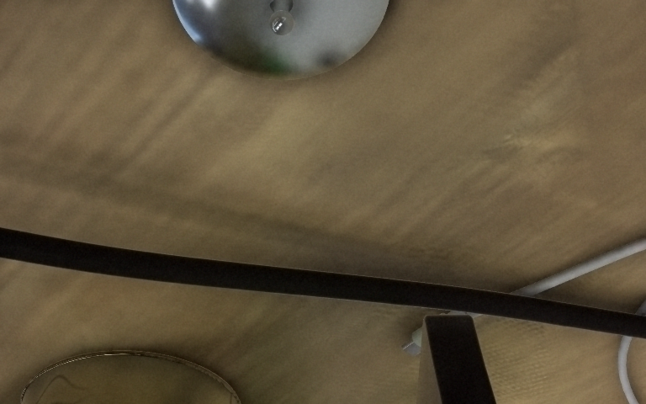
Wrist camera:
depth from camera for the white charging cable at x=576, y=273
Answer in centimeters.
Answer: 26.0 cm
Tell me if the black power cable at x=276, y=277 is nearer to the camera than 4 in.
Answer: No
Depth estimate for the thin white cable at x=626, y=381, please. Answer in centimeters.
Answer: 31.3 cm
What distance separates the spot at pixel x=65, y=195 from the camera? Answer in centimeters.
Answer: 22.9 cm
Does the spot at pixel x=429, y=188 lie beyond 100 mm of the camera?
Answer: Yes
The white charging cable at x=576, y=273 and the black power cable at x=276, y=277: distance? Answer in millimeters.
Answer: 104 mm
